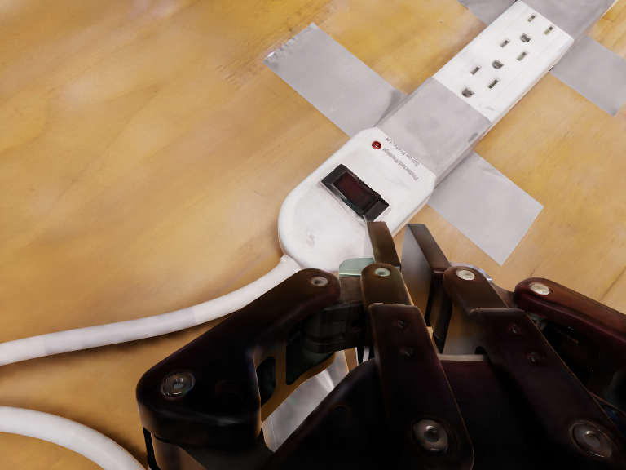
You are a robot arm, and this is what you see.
(1) Work out how far the white power cord at (240, 295) is from the duct tape at (465, 188). [mm] Return JSON.
Solution: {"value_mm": 141}
(2) The power strip switch at (366, 197) is how far from point (499, 59), in mm? Return JSON.
Solution: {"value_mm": 124}
(3) The power strip switch at (366, 197) — depth, in mm? Return JSON.
Solution: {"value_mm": 197}
(4) What's the range from the camera to the white power cord at (240, 295), in mm? Return JSON.
Solution: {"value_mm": 202}
(5) Identify whichever of point (285, 223) and point (360, 115) lies farther from the camera. Return JSON.
Solution: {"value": "point (360, 115)"}
(6) Camera-to-duct tape at (465, 188) range, in mm? Return JSON.
Solution: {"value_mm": 241}
